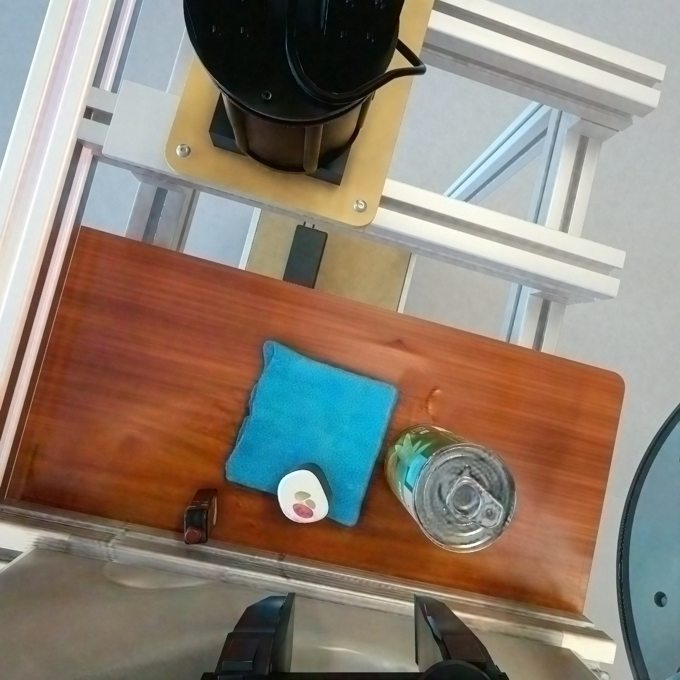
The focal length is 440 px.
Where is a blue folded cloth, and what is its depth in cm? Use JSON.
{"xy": [283, 424], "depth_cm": 33.0}
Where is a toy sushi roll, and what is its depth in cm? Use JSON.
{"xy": [301, 487], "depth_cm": 29.8}
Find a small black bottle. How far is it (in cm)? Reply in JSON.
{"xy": [206, 510], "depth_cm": 28.8}
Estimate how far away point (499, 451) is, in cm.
35.6
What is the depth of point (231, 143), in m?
0.275
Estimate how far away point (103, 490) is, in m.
0.319
